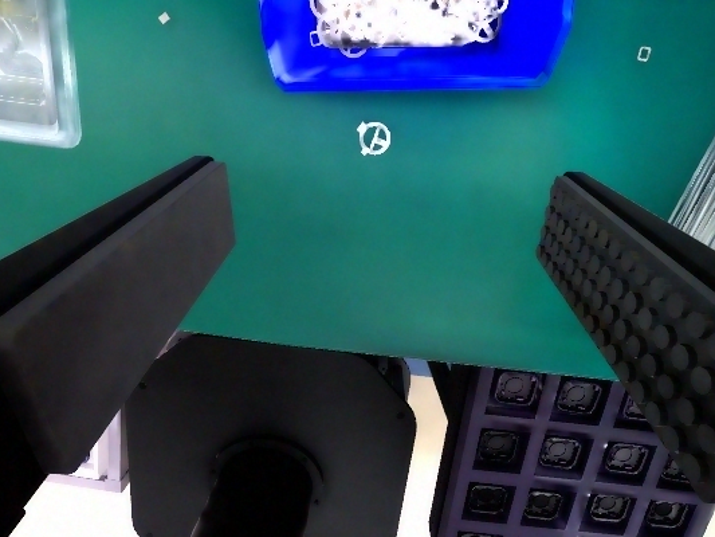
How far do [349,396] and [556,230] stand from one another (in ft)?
2.058

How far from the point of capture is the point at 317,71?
0.645ft

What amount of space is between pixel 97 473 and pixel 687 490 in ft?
2.972

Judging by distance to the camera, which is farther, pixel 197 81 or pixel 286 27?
pixel 197 81

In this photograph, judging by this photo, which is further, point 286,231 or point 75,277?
point 286,231

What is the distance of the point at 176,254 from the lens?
74 mm

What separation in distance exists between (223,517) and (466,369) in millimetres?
377

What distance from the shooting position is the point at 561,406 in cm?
53.6

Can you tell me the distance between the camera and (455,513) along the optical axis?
581 mm

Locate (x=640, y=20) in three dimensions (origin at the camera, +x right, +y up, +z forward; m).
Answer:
(0.140, 0.122, 0.210)

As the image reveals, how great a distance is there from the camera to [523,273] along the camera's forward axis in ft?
0.829

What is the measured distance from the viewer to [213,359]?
26.43 inches

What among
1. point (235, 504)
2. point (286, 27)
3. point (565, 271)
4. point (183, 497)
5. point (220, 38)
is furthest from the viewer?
point (183, 497)

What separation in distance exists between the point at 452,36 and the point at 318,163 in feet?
0.302

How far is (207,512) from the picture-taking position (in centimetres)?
61.2

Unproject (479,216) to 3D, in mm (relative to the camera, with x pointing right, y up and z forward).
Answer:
(69, 29, 244)

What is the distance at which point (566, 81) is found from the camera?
22.0 cm
